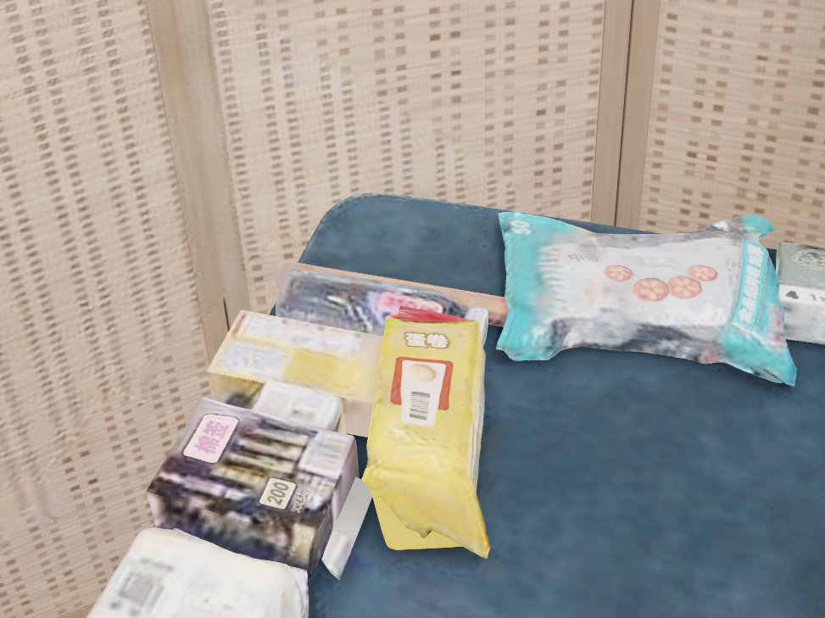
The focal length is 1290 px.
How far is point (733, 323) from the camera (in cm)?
99.7
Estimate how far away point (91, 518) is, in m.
1.648
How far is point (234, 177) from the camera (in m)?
1.449
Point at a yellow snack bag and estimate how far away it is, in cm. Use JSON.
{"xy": [432, 513], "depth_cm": 82.8}
